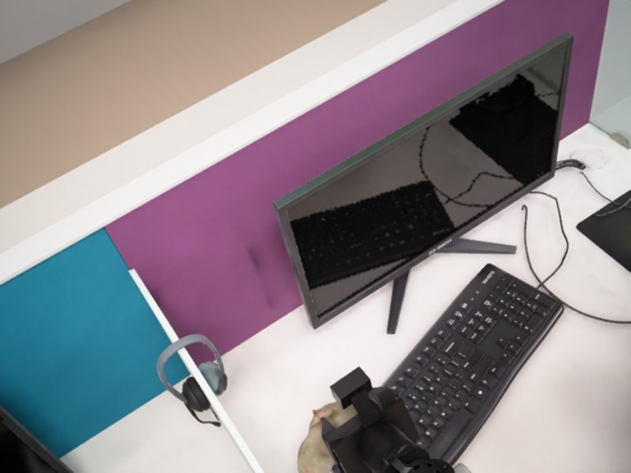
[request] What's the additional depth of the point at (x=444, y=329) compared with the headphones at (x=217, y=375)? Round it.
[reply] about 6 inches
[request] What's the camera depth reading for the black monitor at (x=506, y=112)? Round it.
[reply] about 43 inches
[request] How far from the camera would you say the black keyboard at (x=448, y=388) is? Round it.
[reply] about 45 inches
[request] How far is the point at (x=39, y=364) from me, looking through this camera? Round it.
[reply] about 41 inches
